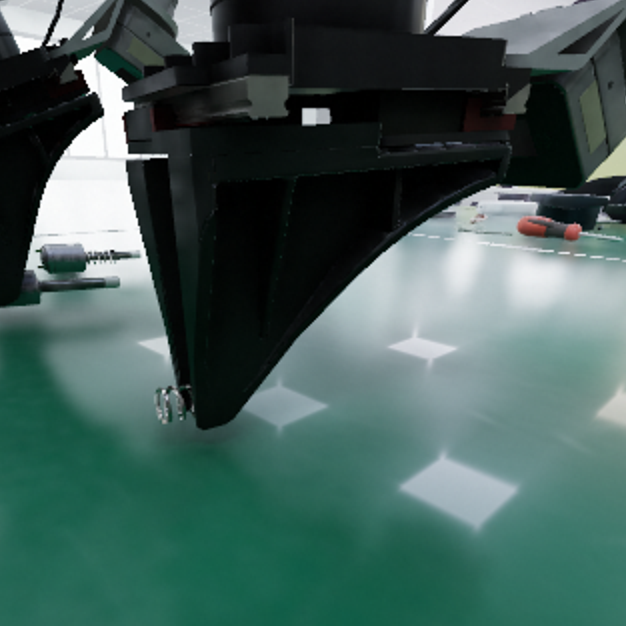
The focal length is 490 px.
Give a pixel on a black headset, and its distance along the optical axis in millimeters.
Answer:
(575, 205), 943 millimeters

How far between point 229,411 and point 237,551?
55mm

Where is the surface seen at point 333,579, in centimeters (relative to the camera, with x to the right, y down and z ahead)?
(0.5, 6.3, 10.4)

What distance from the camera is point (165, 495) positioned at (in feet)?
0.424

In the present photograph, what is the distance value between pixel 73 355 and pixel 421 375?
0.169 metres

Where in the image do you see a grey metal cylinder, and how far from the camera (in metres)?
(75, 263), 0.414 metres

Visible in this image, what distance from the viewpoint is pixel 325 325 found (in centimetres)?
31.2

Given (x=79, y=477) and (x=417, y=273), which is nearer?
(x=79, y=477)

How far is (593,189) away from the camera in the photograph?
1.187 meters

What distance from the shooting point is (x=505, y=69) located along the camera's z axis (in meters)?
0.149

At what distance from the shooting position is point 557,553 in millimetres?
120

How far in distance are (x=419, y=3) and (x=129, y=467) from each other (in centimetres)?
14.4

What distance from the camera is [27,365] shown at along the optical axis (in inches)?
8.55

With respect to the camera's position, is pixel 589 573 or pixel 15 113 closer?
pixel 589 573

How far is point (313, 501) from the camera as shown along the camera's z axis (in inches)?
5.23

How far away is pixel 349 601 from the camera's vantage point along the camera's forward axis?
0.098 metres

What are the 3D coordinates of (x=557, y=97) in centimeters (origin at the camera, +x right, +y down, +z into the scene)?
(7.1, -5.9, 17.6)
